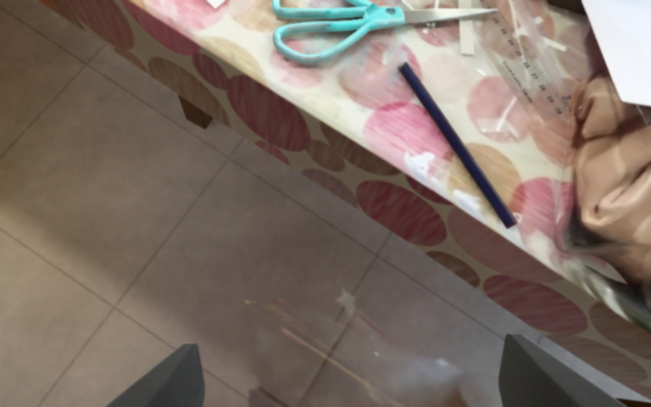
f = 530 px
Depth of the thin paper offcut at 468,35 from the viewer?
~39.3 cm
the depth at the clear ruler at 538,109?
~38.1 cm
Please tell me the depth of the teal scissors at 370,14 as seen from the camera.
~37.9 cm
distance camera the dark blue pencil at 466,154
~36.0 cm
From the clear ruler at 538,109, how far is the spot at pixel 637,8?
~10.1 cm
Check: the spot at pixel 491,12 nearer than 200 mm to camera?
no
